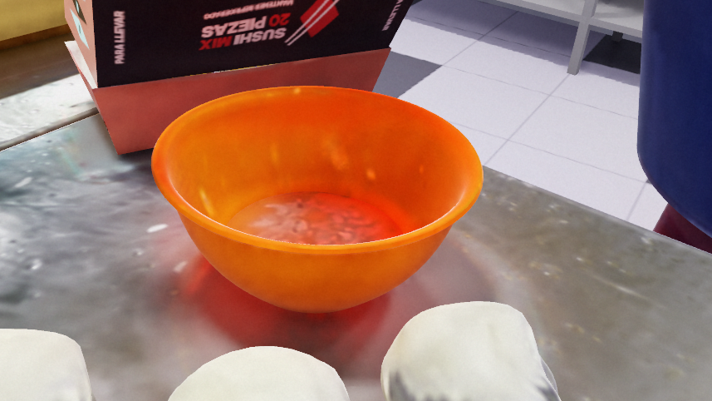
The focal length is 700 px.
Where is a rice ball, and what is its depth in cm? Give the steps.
Position in the image: (487, 383)
Edge pixels: (381, 383), (555, 383)
Size in pixels = 555 - 381 = 174 px
Real size: about 6.7 cm
Depth = focal length * real size / size in pixels = 700 * 6.7 / 174 = 27.0 cm
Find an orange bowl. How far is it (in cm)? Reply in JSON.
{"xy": [287, 204], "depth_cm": 40.9}
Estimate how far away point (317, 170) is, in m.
0.42
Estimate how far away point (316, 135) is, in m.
0.42
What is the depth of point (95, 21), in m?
0.39
